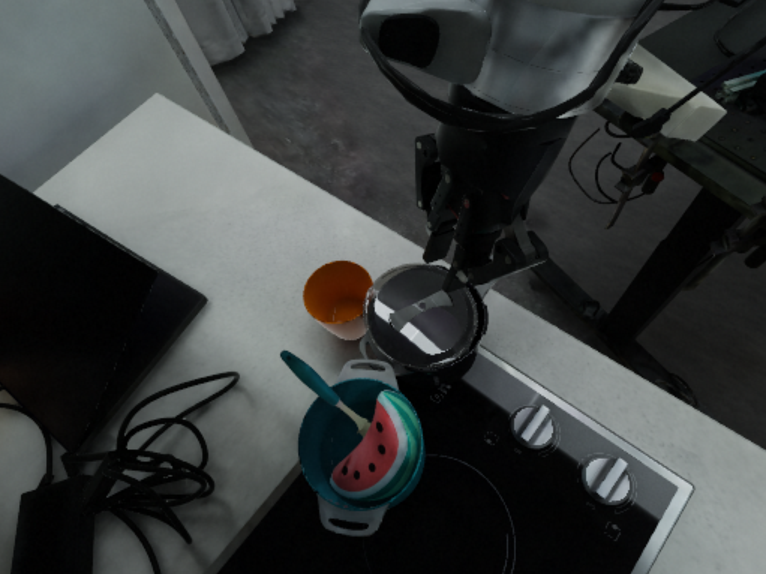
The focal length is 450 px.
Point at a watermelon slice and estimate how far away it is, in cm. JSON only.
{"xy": [378, 477], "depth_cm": 38.8}
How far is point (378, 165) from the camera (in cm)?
185.0
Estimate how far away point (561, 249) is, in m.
1.52
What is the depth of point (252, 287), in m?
0.60
